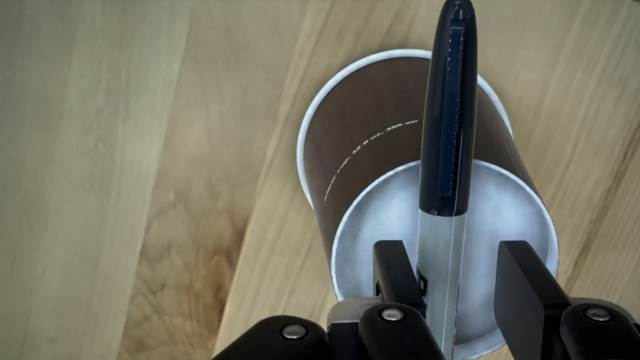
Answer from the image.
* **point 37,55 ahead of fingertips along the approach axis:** 11.9 centimetres
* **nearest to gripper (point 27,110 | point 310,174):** Point 310,174
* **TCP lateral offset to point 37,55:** Left 14.6 centimetres
